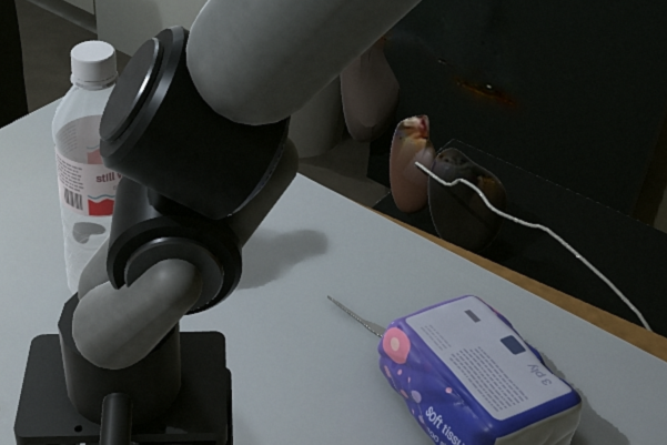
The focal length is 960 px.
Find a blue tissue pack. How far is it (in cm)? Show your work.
Location: (456, 388)
Edges: (426, 433), (524, 340)
Size in the image = √((524 − 426)² + (433 − 340)²) = 135 px
Actual size ≈ 9.5 cm
Distance from the camera = focal length × actual size ÷ size in the image = 960 × 9.5 ÷ 135 = 67.6 cm
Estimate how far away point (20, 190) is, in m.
0.88
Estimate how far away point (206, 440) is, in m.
0.46
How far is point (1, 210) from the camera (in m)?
0.85
